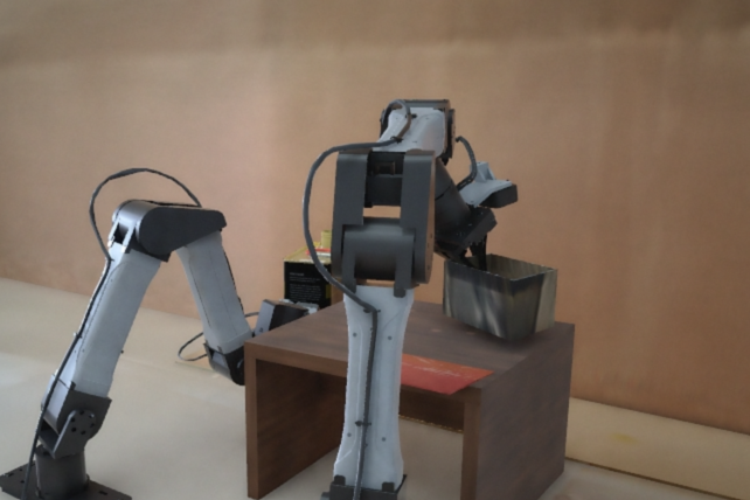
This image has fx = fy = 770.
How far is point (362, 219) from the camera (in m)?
0.722
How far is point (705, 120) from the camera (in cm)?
115.3
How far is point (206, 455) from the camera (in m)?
1.155
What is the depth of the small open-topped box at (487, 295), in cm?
97.9
